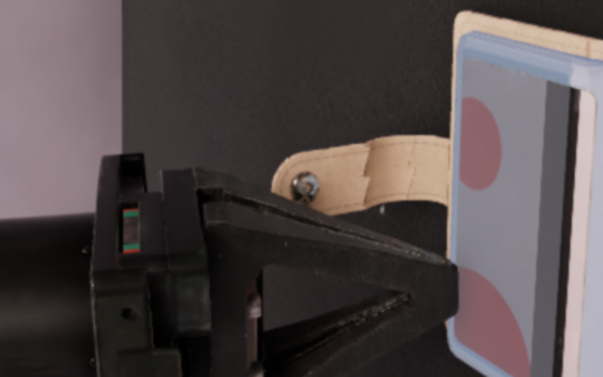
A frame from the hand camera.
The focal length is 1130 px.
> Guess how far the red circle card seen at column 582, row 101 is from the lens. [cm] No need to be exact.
Estimated at 27 centimeters.
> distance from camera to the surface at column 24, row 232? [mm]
It's about 302 millimeters away.
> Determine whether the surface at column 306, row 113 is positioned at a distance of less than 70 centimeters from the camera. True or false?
True
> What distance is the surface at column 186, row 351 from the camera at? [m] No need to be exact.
Estimated at 0.33 meters.
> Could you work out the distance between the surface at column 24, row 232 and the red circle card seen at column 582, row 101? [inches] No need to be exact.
It's about 6 inches.
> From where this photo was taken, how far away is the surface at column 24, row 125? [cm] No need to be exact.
I'd estimate 68 centimeters.
